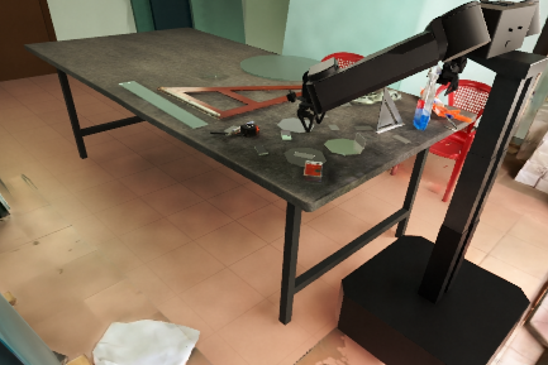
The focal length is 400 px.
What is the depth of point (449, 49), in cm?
102.4
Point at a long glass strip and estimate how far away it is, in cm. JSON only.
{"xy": [174, 109], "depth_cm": 176.2}
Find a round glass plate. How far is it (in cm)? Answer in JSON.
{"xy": [286, 72], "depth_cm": 230.8}
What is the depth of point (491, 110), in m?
1.188
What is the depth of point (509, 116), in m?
1.179
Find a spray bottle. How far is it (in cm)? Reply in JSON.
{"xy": [422, 105], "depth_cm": 167.7}
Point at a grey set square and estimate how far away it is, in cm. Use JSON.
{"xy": [384, 118], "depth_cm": 166.6}
